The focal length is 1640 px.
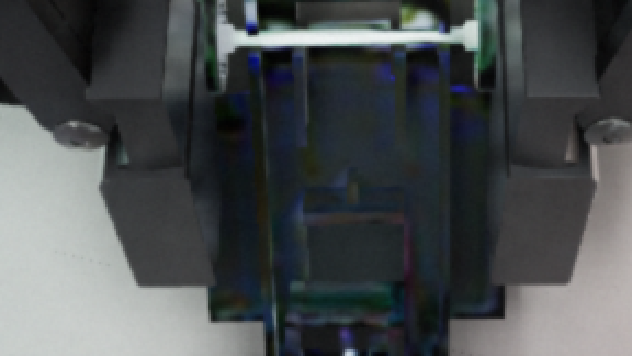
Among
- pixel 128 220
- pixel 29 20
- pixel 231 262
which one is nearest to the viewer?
pixel 29 20

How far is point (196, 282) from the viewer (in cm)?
15.2

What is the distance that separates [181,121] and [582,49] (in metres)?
0.033

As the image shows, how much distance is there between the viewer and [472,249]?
160 millimetres

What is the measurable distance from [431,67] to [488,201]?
14mm

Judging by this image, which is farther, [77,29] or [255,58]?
[255,58]

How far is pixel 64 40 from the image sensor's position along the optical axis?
0.121m

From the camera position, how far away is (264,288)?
16.0 cm

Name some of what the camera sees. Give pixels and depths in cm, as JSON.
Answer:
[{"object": "axle", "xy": [483, 58], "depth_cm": 14.5}]

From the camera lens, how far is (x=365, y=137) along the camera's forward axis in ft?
0.509

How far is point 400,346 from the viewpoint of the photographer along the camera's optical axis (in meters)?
0.136

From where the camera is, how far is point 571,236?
5.60 inches

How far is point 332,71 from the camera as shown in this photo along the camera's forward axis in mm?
152

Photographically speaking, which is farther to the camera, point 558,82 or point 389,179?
point 389,179

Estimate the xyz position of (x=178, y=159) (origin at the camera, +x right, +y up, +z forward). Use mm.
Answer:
(-11, 2, 134)

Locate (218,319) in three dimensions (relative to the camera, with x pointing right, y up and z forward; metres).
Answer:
(-0.010, -0.014, 0.165)

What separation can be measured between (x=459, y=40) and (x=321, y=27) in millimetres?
13
